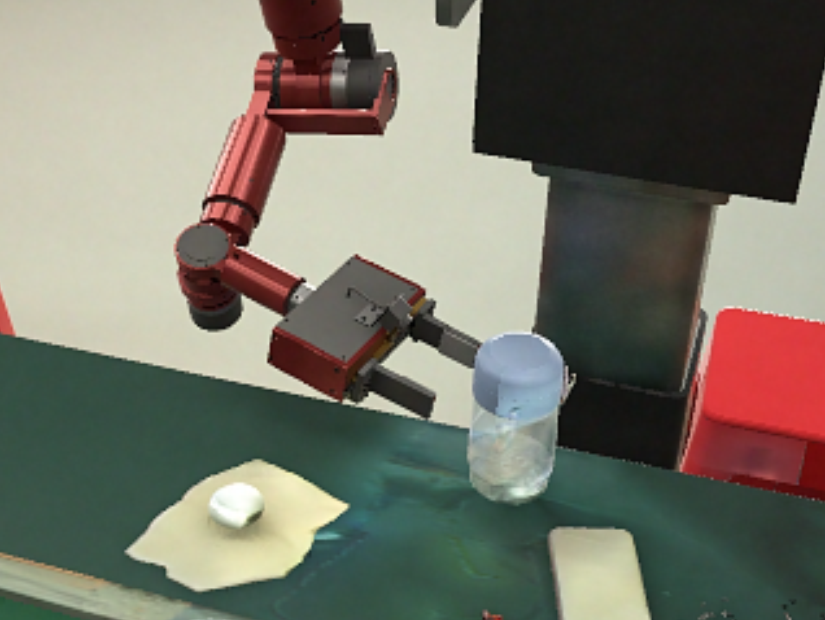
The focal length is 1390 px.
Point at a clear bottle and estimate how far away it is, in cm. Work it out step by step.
Pixel: (530, 444)
Edge pixels: (469, 448), (554, 458)
Span in pixels = √((554 - 469)² + (458 - 448)²) = 86 px
Physical span ≈ 7.7 cm
Distance = focal length × physical span / span in pixels = 1390 × 7.7 / 86 = 124.5 cm
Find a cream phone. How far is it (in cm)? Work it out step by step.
Pixel: (608, 592)
Edge pixels: (555, 602), (643, 590)
Span in pixels = √((643 - 555)² + (602 - 590)²) = 89 px
Physical span ≈ 7.7 cm
Distance = focal length × physical span / span in pixels = 1390 × 7.7 / 89 = 120.3 cm
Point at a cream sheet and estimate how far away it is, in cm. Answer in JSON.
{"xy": [180, 548], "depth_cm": 123.9}
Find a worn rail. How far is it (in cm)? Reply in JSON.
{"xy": [6, 572], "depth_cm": 122.3}
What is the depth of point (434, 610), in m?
1.175
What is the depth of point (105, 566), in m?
1.226
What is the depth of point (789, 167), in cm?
116.3
